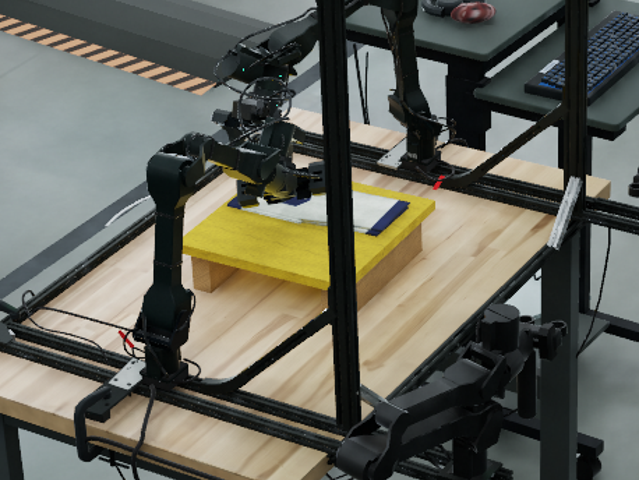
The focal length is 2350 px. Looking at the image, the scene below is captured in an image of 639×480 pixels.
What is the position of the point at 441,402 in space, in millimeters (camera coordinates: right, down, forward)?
(194, 258, 3722)

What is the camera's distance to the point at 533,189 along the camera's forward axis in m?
4.729

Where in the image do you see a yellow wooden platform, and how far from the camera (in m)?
(247, 242), 4.406 m

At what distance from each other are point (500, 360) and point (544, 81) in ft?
4.450

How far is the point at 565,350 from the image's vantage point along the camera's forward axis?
492.0 centimetres

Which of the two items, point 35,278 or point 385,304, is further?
point 35,278

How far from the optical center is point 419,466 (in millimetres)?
3898

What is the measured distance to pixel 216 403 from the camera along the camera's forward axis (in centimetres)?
408.3

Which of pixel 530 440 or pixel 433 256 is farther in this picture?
pixel 530 440

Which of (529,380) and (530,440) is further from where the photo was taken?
(530,440)

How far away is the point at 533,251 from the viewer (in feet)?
14.906

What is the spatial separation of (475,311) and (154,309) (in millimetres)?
637

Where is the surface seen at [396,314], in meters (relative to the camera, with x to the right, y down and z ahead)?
(0.144, 0.139, 4.359)

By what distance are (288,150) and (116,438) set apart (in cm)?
63.5

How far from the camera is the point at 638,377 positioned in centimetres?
574.8

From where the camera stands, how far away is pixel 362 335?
14.106 feet

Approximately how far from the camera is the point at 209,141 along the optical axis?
4.061m

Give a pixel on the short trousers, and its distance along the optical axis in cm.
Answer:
(366, 221), 443.9 cm

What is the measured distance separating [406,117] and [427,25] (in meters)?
0.457
